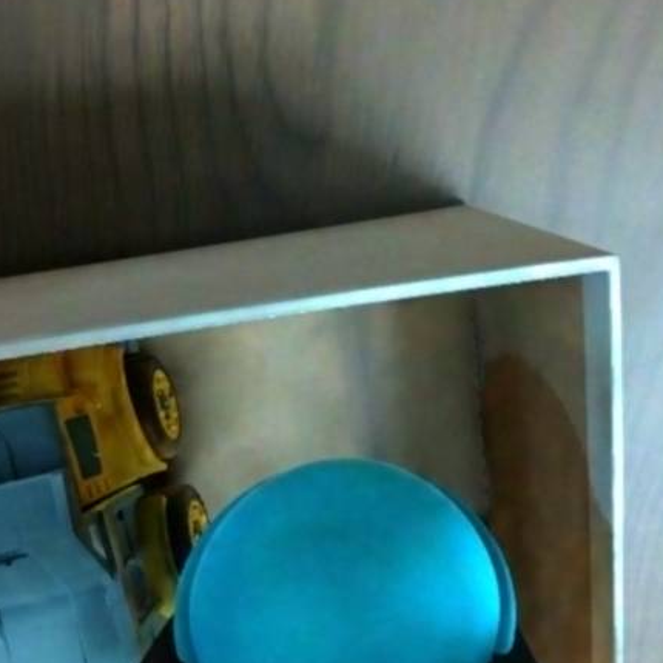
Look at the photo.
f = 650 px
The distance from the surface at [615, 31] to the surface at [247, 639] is twenty centimetres.
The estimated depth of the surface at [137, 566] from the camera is seventeen centimetres.
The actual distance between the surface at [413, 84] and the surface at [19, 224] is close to thirteen centimetres.
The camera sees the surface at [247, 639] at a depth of eight centimetres.
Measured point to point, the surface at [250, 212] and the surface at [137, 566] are eleven centimetres apart.
